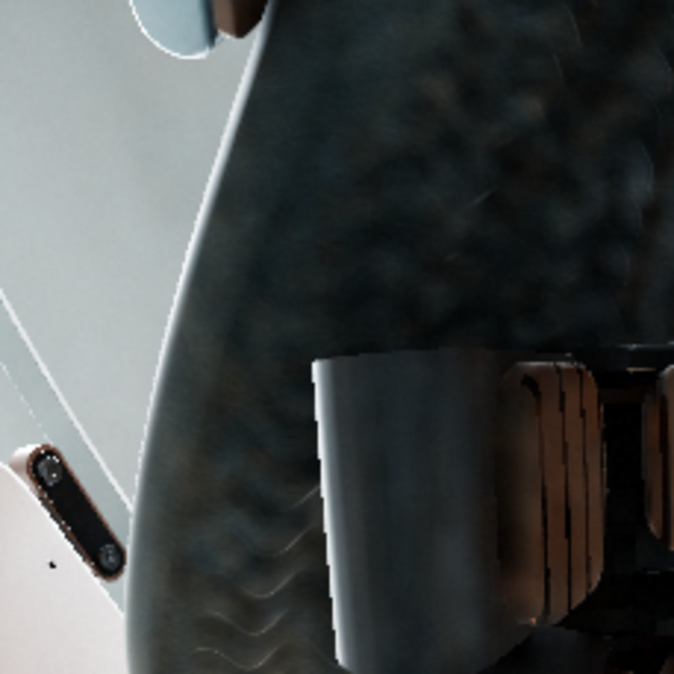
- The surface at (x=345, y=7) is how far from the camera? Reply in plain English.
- Somewhere near 0.072 m.
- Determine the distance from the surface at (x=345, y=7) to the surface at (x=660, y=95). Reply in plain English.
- approx 0.041 m
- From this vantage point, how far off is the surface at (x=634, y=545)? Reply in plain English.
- About 0.055 m from the camera.
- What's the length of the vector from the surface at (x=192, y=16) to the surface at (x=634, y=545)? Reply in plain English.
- roughly 0.077 m
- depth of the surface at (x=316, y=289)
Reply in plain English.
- The surface at (x=316, y=289) sits about 0.075 m away.
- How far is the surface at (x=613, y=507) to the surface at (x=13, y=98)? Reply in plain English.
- 2.015 m
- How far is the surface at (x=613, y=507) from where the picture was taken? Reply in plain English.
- 0.058 m or so.
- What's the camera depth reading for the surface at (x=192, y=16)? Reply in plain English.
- About 0.078 m.
